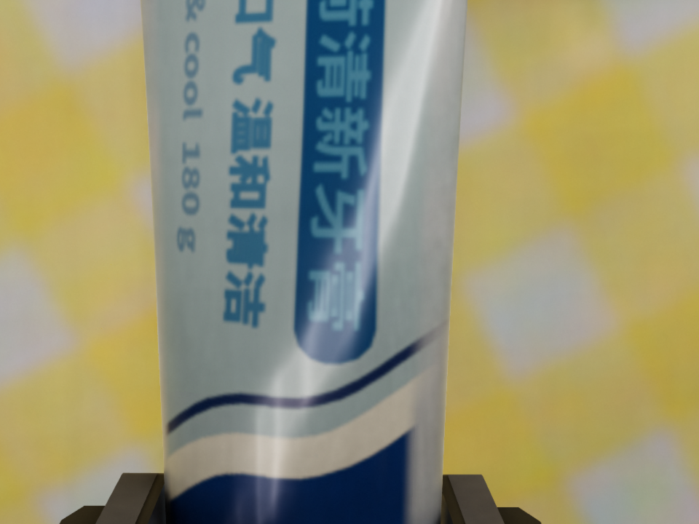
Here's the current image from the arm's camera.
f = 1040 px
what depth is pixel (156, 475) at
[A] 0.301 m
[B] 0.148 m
[B] 0.148 m
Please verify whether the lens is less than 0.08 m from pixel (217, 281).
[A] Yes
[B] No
[B] No
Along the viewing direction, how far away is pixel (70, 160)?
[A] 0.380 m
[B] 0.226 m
[B] 0.226 m
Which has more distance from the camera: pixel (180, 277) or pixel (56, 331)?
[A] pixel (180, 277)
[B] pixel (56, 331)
[B] pixel (56, 331)
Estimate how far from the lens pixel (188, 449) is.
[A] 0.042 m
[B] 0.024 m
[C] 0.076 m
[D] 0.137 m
[D] 0.137 m
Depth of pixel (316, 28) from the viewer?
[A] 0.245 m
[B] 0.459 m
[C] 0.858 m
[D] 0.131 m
[D] 0.131 m
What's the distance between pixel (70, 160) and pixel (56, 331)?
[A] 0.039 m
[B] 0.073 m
[A] 0.039 m
